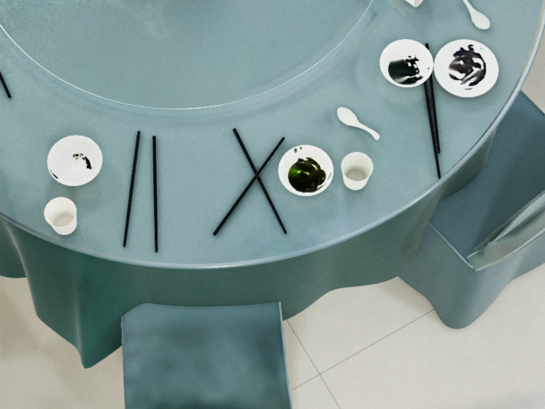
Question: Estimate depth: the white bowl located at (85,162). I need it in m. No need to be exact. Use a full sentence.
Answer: The z-distance from the camera to the white bowl located at (85,162) is 2.9 m.

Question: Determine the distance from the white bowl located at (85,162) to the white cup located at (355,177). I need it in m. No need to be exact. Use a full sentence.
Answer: The white bowl located at (85,162) and the white cup located at (355,177) sit about 0.6 m from each other.

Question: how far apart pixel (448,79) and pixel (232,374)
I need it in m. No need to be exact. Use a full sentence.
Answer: Taking depth into account, pixel (448,79) and pixel (232,374) are 0.8 m apart.

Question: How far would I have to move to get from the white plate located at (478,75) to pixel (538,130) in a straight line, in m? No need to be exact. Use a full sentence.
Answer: The vector from the white plate located at (478,75) to pixel (538,130) has a length of 0.4 m.

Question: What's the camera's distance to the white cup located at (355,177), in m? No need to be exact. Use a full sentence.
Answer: The distance from the camera to the white cup located at (355,177) is 2.9 m.

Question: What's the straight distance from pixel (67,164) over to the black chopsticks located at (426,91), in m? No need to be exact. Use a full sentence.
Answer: The direct distance between pixel (67,164) and the black chopsticks located at (426,91) works out to 0.8 m.

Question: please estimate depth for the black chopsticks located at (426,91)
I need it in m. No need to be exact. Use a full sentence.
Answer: The distance between the lens and the black chopsticks located at (426,91) is 3.0 m.

